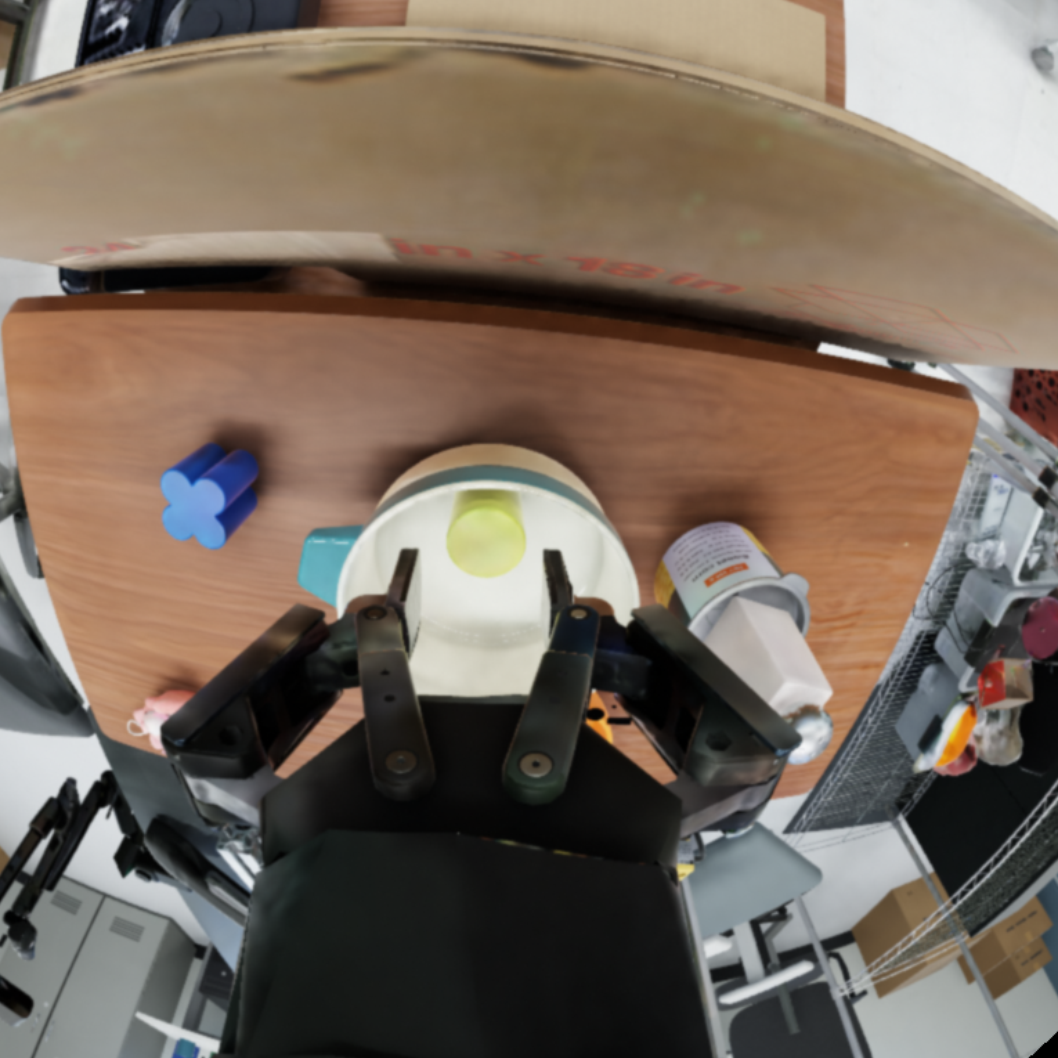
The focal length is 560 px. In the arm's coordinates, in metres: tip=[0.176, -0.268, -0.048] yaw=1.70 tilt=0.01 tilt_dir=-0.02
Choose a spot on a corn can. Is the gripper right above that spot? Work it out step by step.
Corn can: pixel (708, 560)
Going straight down, the gripper lands at: (482, 552)
Gap right in the image ≈ 0.103 m
Gap up in the image ≈ -0.023 m
Image right, in the arm's axes = (cos(yaw), sin(yaw)) = (cos(1.70), sin(1.70)) = (-0.129, 0.992)
Image up, in the arm's axes = (-sin(yaw), cos(yaw)) = (-0.992, -0.129)
Move = gap right · image right + gap up · image up = 0.103 · (-0.129, 0.992) + (-0.023) · (-0.992, -0.129) = (0.010, 0.105) m
Goal = tip + move = (0.176, -0.268) + (0.010, 0.105) = (0.186, -0.163) m
Distance to move = √(0.010² + 0.105²) = 0.105 m
Lined up (within 0.02 m)? 0.105 ≥ 0.02, so no
